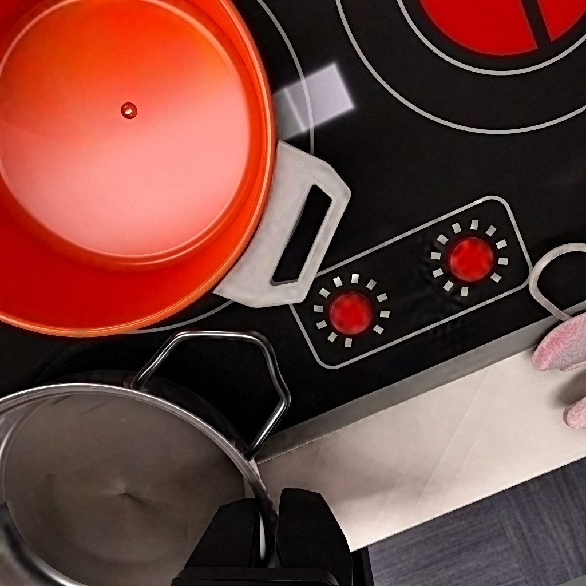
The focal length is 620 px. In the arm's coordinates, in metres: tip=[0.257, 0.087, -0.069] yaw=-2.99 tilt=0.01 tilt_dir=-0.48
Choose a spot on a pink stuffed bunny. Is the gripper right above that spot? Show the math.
Pink stuffed bunny: at (565, 352)
Where the gripper would land: (273, 486)
Gap right in the picture ≈ 0.083 m
Gap up in the picture ≈ 0.049 m
Picture right, in the arm's axes = (cos(yaw), sin(yaw)) = (cos(-2.99), sin(-2.99)) = (-0.989, -0.151)
Picture up, in the arm's axes = (-sin(yaw), cos(yaw)) = (0.151, -0.989)
Move = gap right * picture right + gap up * picture up = 0.083 * (-0.989, -0.151) + 0.049 * (0.151, -0.989) = (-0.075, -0.061) m
New position = tip + move = (0.257, 0.087) + (-0.075, -0.061) = (0.182, 0.026) m
Distance to move = sqrt((-0.075)^2 + (-0.061)^2) = 0.097 m
Lined up (within 0.02 m)? 0.097 >= 0.02, so no
